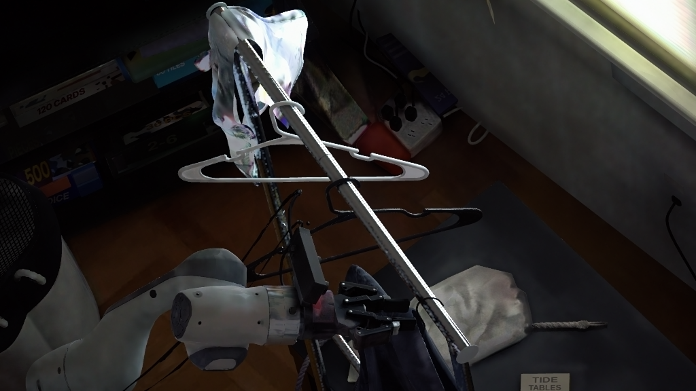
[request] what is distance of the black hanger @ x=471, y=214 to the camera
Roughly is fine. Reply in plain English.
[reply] About 15 feet from the camera.
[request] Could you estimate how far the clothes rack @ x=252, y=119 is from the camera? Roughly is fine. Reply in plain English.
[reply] That's 15 feet.
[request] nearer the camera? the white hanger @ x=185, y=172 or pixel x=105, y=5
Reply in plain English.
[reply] The white hanger @ x=185, y=172 is in front.
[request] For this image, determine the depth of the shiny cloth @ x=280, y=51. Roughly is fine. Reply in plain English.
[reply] I'd estimate 15 feet.
